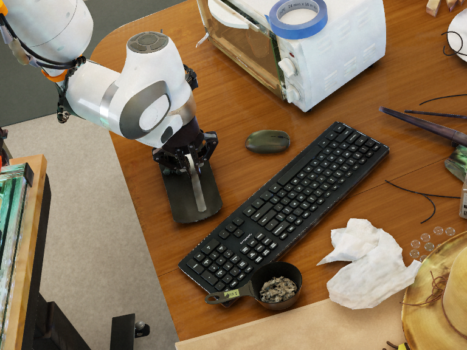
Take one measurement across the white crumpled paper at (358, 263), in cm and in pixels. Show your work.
Physical size: about 14.5 cm
Edge pixels: (326, 284), (396, 241)
Size in the image = sqrt((396 - 326)^2 + (284 - 241)^2) = 82 px
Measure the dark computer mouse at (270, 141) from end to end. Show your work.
Physical size: about 9.4 cm
Edge pixels: (245, 141), (290, 141)
Size in the image = 290 - 245 = 45 px
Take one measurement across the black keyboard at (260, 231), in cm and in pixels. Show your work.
Physical size: about 44.7 cm
Edge pixels: (200, 286), (367, 135)
Size in the image = sqrt((367 - 200)^2 + (286 - 135)^2) = 225 px
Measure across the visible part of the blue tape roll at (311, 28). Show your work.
Physical size: about 11.7 cm
Edge pixels: (267, 19), (327, 19)
Size in the image = 327 - 267 = 60 px
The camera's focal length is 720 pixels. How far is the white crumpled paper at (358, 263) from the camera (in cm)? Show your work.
Distance = focal length * physical size / size in the image = 720 * 14.5 / 82 = 127.3 cm
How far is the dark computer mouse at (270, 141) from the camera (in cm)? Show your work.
Distance = focal length * physical size / size in the image = 720 * 9.4 / 45 = 150.4 cm
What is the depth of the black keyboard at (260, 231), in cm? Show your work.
Distance = focal length * physical size / size in the image = 720 * 44.7 / 225 = 143.0 cm
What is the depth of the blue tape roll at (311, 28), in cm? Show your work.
Distance = focal length * physical size / size in the image = 720 * 11.7 / 60 = 140.4 cm
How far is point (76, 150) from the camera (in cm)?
267.4
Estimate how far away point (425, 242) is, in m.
1.278
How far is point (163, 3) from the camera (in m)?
3.118
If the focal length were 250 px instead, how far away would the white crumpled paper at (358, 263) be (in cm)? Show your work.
Distance = focal length * physical size / size in the image = 250 * 14.5 / 82 = 44.2 cm
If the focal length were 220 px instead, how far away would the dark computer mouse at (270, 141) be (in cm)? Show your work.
Distance = focal length * physical size / size in the image = 220 * 9.4 / 45 = 46.0 cm
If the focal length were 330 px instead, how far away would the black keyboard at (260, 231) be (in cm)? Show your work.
Distance = focal length * physical size / size in the image = 330 * 44.7 / 225 = 65.6 cm
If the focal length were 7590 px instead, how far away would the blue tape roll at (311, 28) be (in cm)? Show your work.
Distance = focal length * physical size / size in the image = 7590 * 11.7 / 60 = 1480.0 cm
